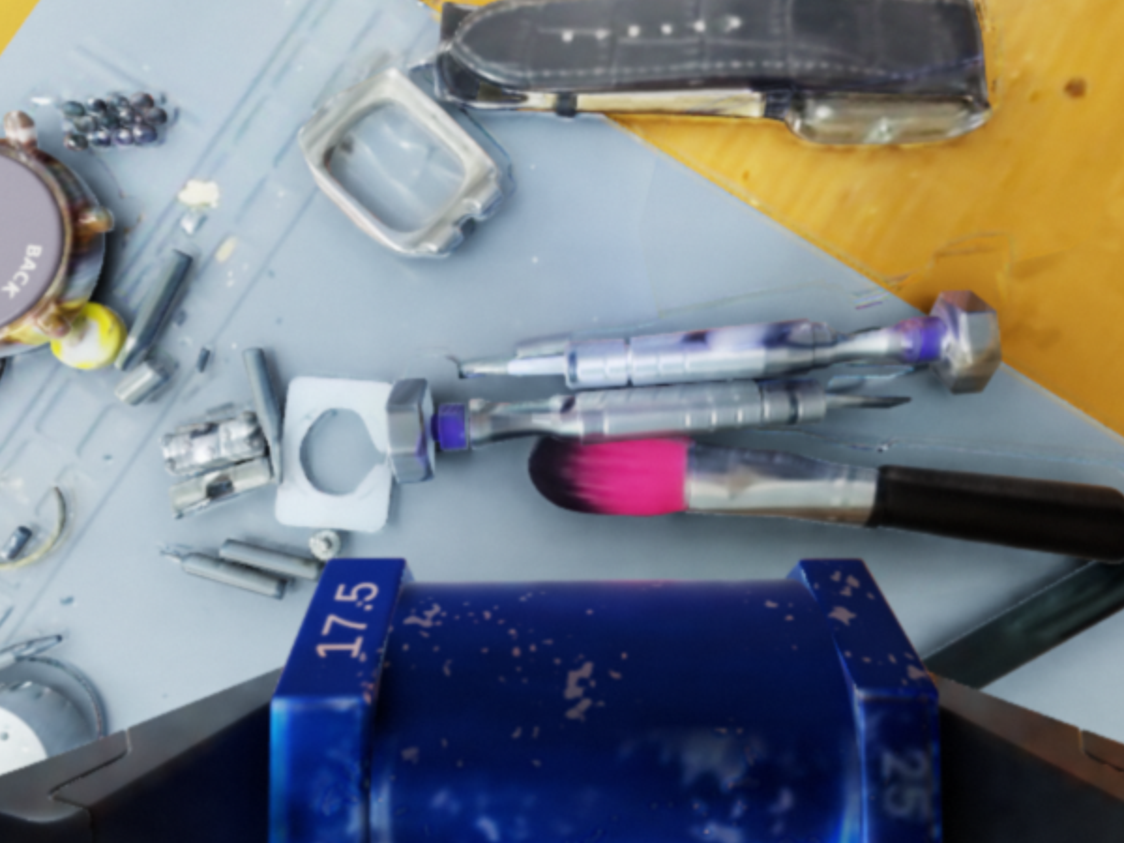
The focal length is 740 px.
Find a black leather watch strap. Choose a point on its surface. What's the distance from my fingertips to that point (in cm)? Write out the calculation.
Where the fingertips would meet: at (581, 689), depth ≈ 11.0 cm
Black leather watch strap: at (714, 59), depth ≈ 15.4 cm
Ahead = object depth - fingertip depth = 15.4 - 11.0 = 4.4 cm
Right of the fingertips ≈ 2.8 cm
Down from the fingertips ≈ -11.3 cm
Distance = sqrt(ahead^2 + right^2 + down^2) = sqrt(4.4^2 + 2.8^2 + (-11.3)^2) = 12.4 cm
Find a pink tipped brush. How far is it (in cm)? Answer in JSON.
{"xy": [973, 504], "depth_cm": 14.8}
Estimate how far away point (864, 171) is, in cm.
16.9
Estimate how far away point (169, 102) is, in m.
0.17
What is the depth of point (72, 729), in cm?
15.1
